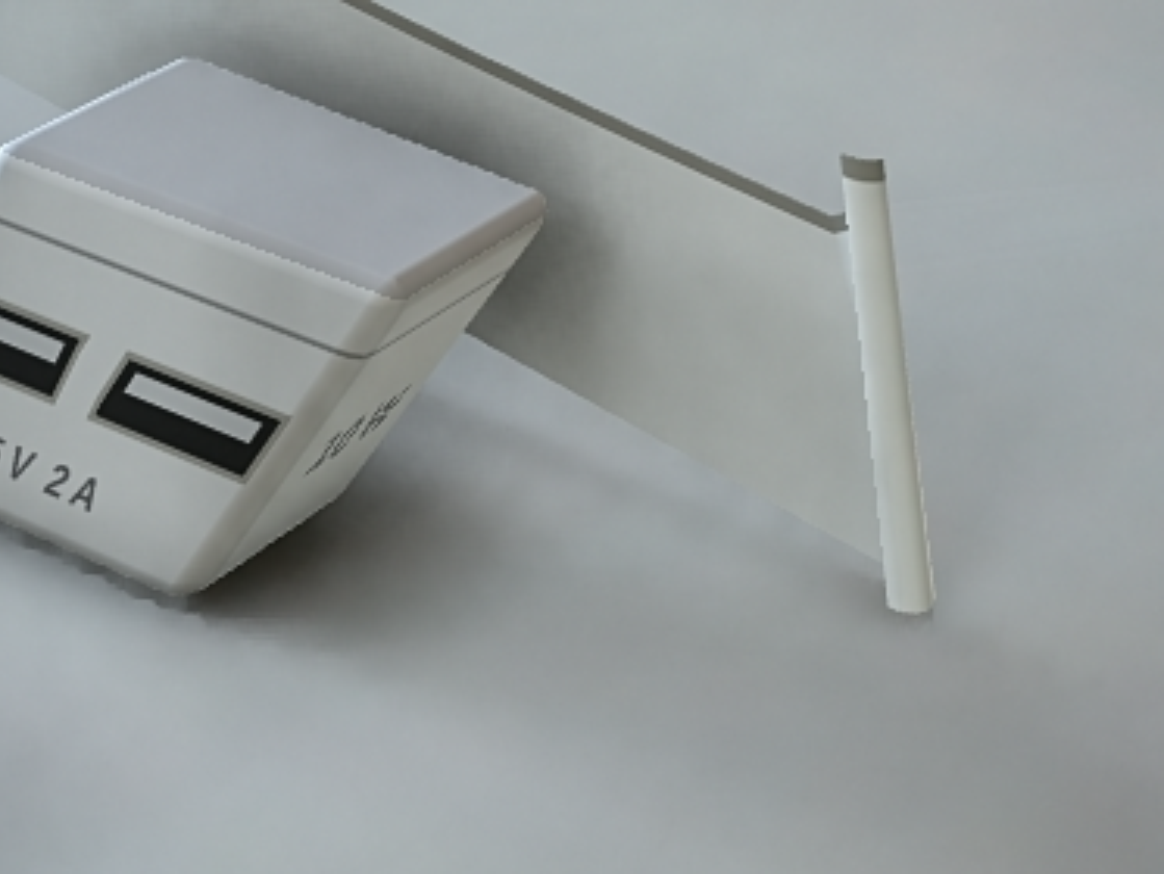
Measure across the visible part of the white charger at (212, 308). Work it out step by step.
Physical span ≈ 3.9 cm
Opposite edges: (98, 564), (306, 100)
Span in pixels = √((306 − 98)² + (564 − 100)²) = 508 px
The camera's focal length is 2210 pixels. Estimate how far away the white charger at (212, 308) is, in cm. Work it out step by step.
Distance = focal length × physical span / span in pixels = 2210 × 3.9 / 508 = 17.0 cm
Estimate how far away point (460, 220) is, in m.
0.16
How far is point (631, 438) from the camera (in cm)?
18.6
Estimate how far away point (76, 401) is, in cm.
16.1
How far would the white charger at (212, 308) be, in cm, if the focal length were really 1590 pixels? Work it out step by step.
Distance = focal length × physical span / span in pixels = 1590 × 3.9 / 508 = 12.2 cm
